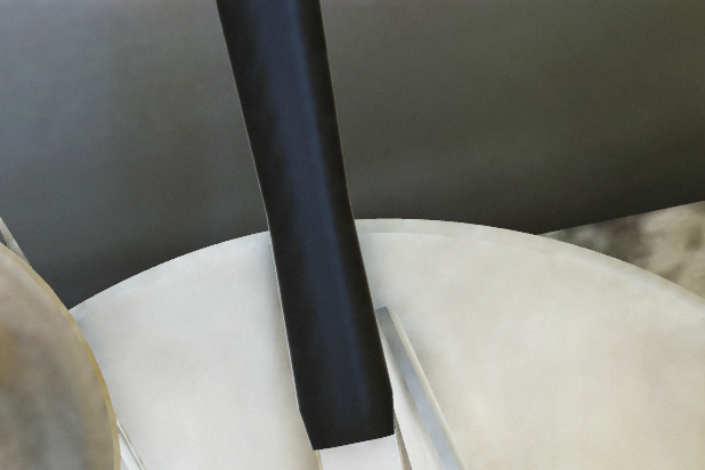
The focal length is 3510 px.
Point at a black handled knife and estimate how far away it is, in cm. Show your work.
Location: (308, 282)
Endpoints: (288, 351), (379, 332)
Apparent size = √((379 − 288)² + (351 − 332)²) = 93 px
Physical size ≈ 1.5 cm
Distance = focal length × physical size / apparent size = 3510 × 1.5 / 93 = 56.6 cm
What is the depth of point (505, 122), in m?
0.731
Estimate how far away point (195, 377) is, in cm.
60.0
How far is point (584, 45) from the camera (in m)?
0.715
